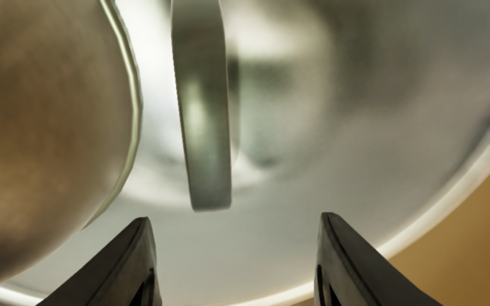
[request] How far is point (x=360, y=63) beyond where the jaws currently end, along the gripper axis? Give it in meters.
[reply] Along where the gripper points, the separation between its tips and point (x=360, y=63) is 0.102 m.
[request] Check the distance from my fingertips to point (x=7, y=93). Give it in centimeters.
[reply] Point (x=7, y=93) sits 8.0 cm from the gripper's fingertips.
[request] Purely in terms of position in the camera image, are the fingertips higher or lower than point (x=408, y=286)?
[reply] The fingertips are higher in the camera image.
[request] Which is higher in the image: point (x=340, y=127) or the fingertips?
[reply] In the image, point (x=340, y=127) appears higher than the fingertips.
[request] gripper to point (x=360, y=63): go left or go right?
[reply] Relative to my fingers, point (x=360, y=63) is on my right.
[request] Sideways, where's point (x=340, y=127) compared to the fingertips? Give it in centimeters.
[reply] The horizontal offset in the image from the tool tip to point (x=340, y=127) is 5.3 cm right.
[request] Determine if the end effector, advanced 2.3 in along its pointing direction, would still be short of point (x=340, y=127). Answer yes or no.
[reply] Yes.
